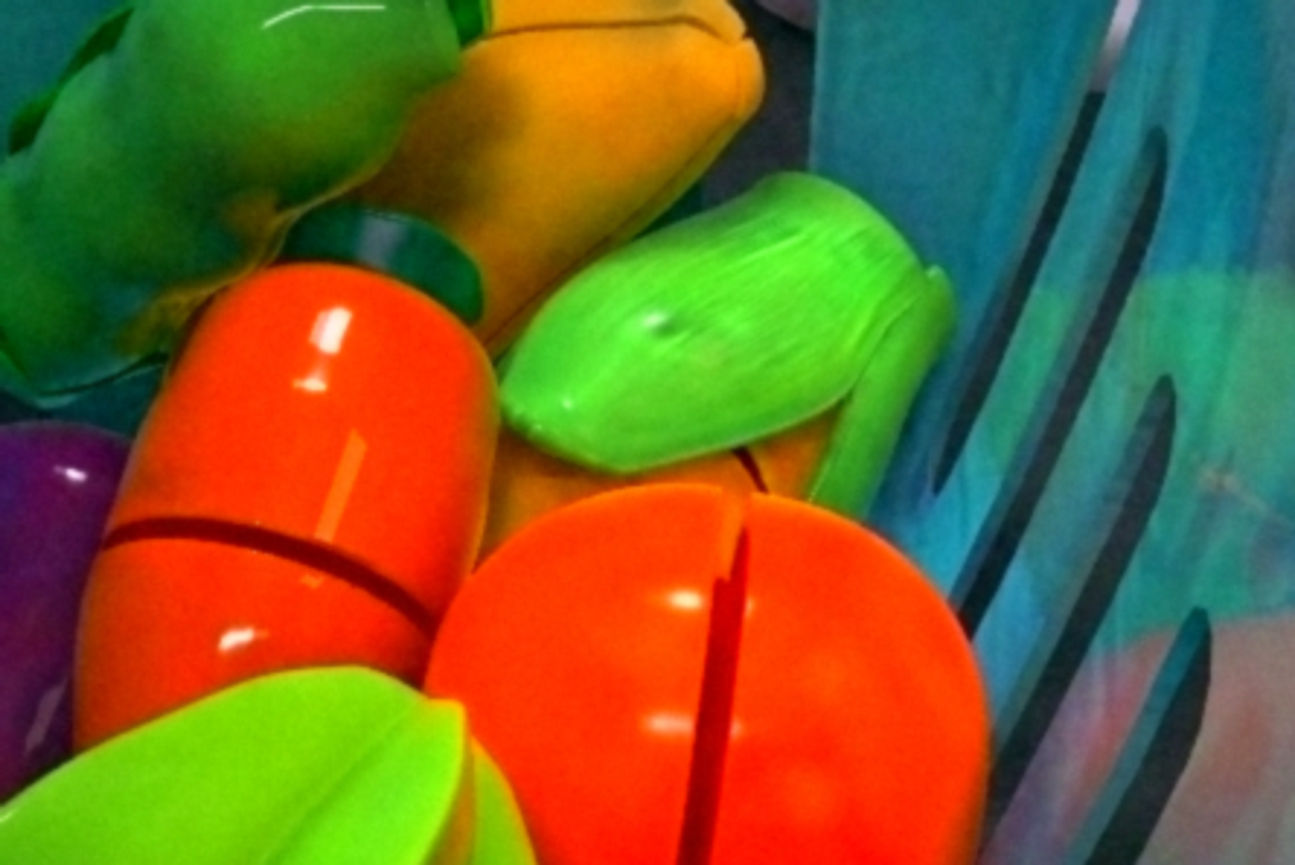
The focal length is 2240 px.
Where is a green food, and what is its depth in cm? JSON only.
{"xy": [696, 307], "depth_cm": 24.6}
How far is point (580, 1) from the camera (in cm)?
25.2
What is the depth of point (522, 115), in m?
0.250
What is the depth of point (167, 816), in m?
0.156
